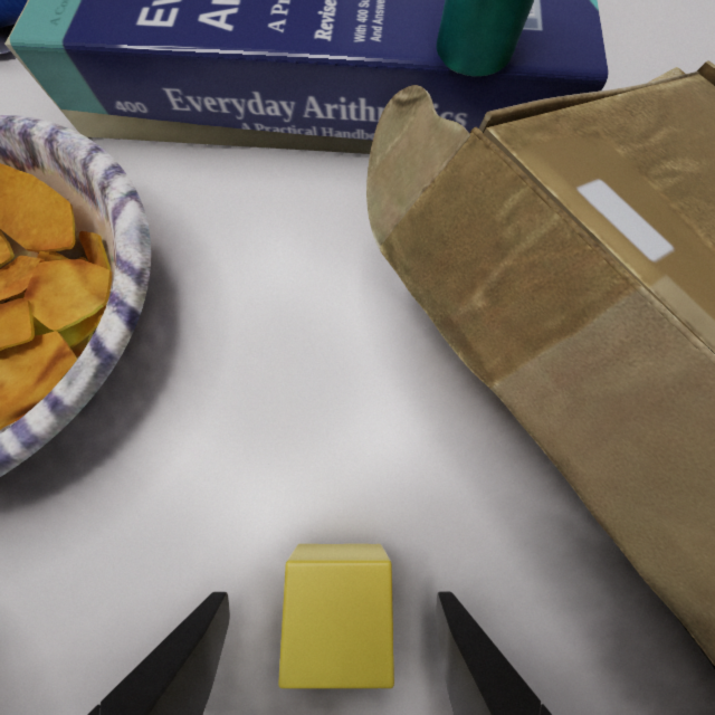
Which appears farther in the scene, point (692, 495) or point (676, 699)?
point (676, 699)

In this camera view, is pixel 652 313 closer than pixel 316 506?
Yes

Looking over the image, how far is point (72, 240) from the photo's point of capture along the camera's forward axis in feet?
0.462

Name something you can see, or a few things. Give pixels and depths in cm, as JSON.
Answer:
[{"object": "yellow block", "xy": [336, 597], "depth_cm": 9.9}]

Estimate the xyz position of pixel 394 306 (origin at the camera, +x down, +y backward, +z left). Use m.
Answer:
(-0.022, -0.157, -0.016)

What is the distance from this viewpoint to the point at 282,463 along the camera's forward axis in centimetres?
13.8

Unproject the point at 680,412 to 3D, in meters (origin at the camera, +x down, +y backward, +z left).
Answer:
(0.011, -0.074, -0.065)

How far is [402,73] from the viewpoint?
146mm

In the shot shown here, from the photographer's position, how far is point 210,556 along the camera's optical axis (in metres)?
0.128

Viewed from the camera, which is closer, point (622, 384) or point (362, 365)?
point (622, 384)

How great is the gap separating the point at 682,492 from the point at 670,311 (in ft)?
0.124

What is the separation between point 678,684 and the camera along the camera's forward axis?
0.383 feet

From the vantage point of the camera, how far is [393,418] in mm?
143

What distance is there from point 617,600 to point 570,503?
0.032m

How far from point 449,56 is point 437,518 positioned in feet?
0.568

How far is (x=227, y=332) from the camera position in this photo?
0.154 metres

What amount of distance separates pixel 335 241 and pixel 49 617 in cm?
17.4

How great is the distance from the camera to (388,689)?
0.382 ft
